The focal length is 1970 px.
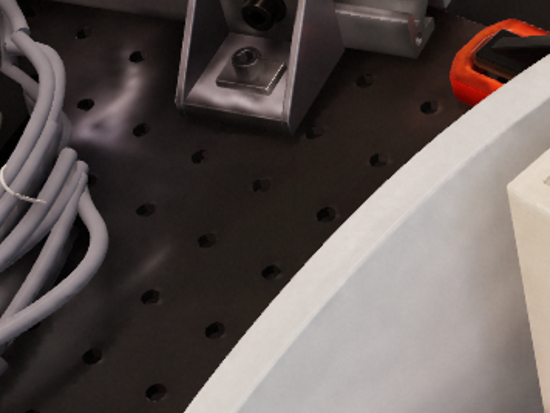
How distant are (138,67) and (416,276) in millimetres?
307

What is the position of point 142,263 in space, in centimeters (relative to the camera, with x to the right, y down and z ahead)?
(-3.8, 1.7, 57.2)

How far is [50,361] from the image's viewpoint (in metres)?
0.553

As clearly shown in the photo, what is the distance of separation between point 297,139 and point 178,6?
0.072 meters

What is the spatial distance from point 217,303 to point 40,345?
5.2cm

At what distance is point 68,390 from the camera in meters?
0.544

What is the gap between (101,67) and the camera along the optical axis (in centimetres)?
63.8

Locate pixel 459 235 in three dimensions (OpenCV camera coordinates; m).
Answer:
(0.032, 0.005, 0.343)

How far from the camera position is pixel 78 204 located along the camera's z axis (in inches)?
22.74

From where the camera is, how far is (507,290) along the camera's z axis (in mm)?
362

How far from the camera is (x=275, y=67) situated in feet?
1.979

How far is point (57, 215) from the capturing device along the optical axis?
1.873 ft

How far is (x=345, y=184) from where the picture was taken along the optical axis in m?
0.577

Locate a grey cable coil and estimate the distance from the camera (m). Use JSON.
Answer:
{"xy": [3, 133], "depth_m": 0.590}
